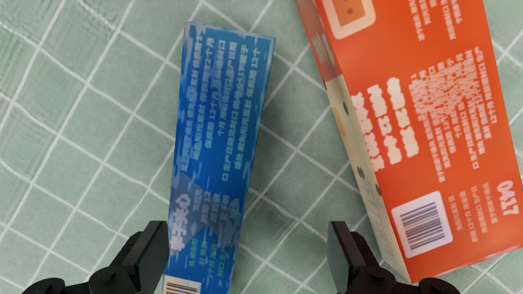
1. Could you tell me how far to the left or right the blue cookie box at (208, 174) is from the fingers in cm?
Left: 2.6cm
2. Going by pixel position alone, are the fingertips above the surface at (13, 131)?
No
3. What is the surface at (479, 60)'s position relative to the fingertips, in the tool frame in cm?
Right: 13.2cm, up: 8.2cm, forward: 5.1cm
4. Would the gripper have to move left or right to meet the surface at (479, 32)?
Right
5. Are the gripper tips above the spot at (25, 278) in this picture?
Yes
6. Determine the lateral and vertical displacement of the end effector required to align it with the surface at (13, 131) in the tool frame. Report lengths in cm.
Left: 18.3cm, up: 2.9cm
